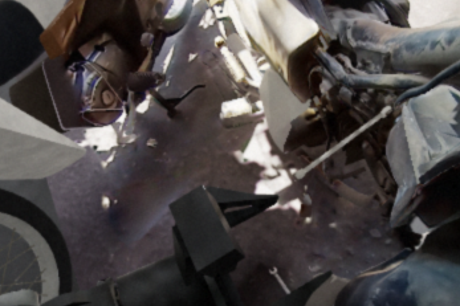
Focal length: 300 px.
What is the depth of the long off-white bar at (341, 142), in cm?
38.9
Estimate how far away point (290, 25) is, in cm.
46.9
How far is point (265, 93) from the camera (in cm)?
60.4
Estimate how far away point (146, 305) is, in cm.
19.7
